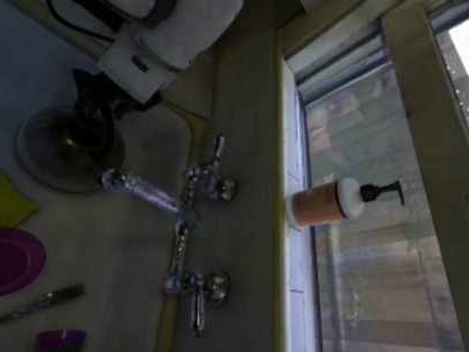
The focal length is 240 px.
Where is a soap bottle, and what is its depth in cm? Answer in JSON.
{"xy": [344, 194], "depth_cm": 36.8}
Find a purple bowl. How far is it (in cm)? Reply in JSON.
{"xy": [5, 258], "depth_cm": 45.3}
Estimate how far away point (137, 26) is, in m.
0.29
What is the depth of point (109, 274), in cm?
57.7
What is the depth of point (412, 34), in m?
0.44
